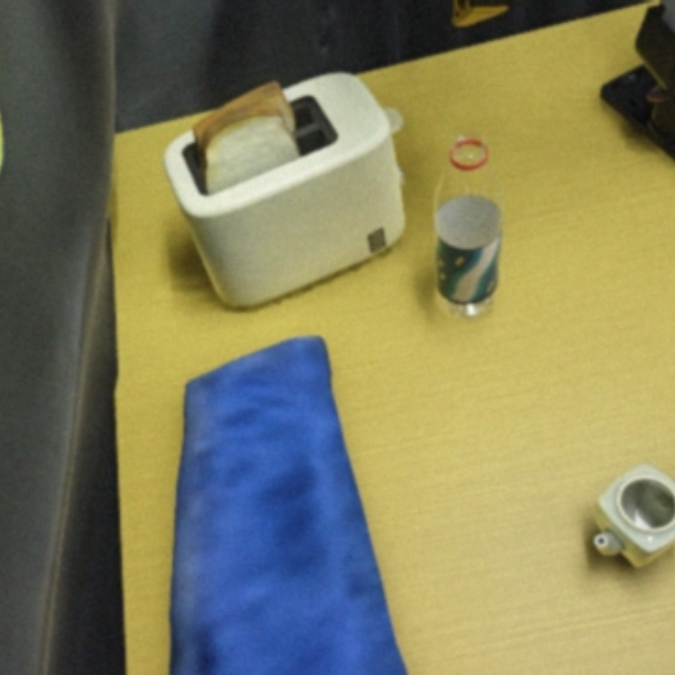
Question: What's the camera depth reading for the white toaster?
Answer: About 877 millimetres.

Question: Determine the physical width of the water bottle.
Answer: 61 millimetres or so.

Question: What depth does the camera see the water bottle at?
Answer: About 741 millimetres.

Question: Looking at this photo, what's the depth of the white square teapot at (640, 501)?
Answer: Roughly 746 millimetres from the viewpoint.

